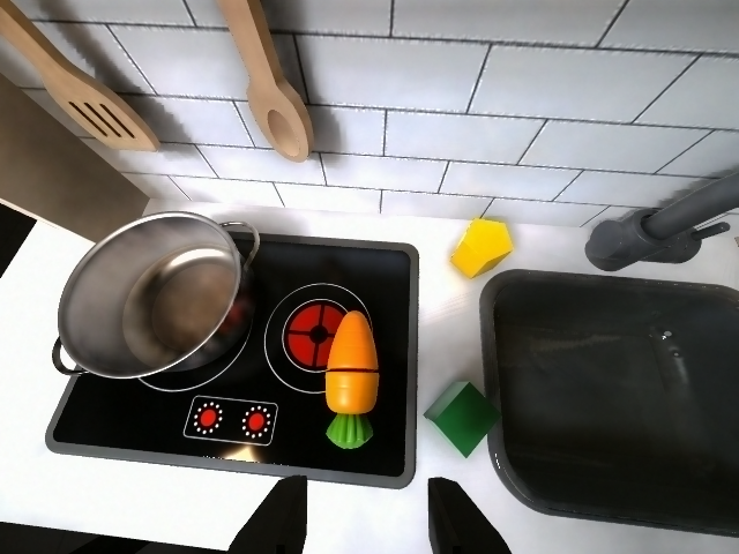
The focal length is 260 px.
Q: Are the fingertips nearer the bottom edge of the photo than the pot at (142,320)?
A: Yes
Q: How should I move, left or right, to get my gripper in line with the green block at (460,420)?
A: Right
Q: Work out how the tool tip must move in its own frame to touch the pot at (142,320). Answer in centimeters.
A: 19.4 cm to the left, 6.3 cm up and 11.1 cm forward
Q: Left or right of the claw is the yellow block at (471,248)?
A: Right
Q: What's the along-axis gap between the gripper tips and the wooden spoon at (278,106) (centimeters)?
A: 2.4 cm
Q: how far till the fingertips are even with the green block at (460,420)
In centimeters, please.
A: 5.2 cm
